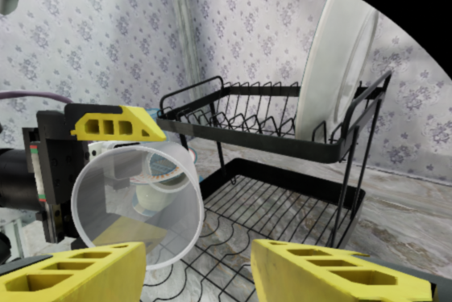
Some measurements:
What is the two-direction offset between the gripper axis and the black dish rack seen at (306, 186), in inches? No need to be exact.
9 inches to the right / 4 inches down
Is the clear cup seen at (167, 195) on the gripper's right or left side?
left
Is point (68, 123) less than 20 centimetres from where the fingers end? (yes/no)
yes
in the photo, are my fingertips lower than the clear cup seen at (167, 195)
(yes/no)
yes
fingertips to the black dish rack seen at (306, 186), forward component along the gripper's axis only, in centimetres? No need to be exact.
37 centimetres
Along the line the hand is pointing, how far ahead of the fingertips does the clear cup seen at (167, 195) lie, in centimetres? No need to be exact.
16 centimetres
